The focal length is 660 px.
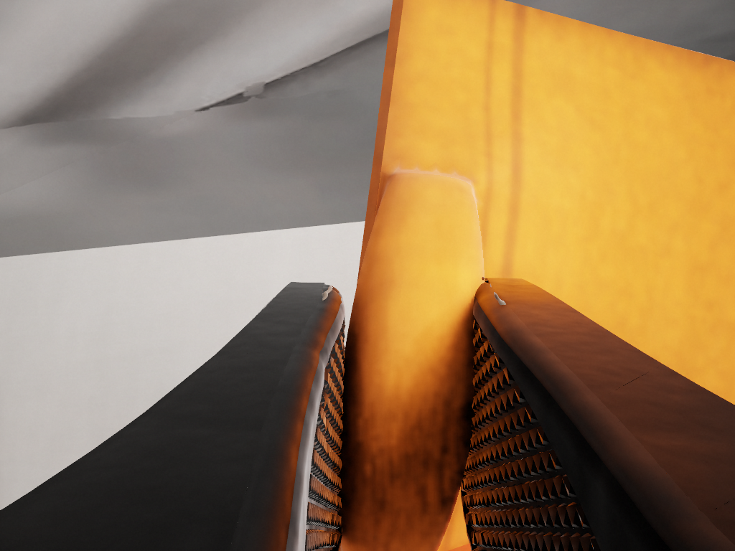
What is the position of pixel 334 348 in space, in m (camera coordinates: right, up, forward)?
(-0.003, -0.006, 0.054)

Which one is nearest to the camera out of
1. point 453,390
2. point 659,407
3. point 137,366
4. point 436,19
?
point 659,407

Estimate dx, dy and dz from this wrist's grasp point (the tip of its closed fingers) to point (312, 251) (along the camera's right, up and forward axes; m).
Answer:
(-0.044, 0.026, 0.397)

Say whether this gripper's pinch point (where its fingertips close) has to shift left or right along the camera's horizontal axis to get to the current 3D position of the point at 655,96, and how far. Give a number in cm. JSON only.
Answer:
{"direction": "right", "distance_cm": 4.1}

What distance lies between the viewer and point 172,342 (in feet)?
1.48

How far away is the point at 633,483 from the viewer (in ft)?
0.10

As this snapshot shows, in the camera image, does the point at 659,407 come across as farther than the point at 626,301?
No

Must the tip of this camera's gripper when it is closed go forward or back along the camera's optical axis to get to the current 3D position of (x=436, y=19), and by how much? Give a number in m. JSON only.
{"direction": "forward", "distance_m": 0.023}

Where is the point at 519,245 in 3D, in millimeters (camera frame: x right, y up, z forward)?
(20, 4, 86)

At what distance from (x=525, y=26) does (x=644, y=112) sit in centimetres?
2.3

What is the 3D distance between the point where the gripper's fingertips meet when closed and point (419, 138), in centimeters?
2.9

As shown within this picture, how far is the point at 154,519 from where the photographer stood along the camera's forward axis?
27 millimetres

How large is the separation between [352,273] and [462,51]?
0.37 metres

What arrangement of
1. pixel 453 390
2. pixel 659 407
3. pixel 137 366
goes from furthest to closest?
pixel 137 366 → pixel 453 390 → pixel 659 407

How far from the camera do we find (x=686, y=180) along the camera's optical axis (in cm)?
10.4

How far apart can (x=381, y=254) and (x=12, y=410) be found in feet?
1.50

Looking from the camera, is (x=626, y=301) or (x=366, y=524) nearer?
(x=366, y=524)

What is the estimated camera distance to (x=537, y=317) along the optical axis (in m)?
0.05

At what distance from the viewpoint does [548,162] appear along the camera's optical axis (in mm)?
92

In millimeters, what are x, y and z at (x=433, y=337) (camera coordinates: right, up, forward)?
(6, -5, 58)

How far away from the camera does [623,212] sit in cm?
10.0

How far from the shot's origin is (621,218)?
99mm

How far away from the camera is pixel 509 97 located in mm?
92

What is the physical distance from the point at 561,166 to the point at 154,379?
0.40 meters

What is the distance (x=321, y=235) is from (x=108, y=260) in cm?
15.7

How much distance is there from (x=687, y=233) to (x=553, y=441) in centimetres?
7.7

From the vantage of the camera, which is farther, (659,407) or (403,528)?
(403,528)
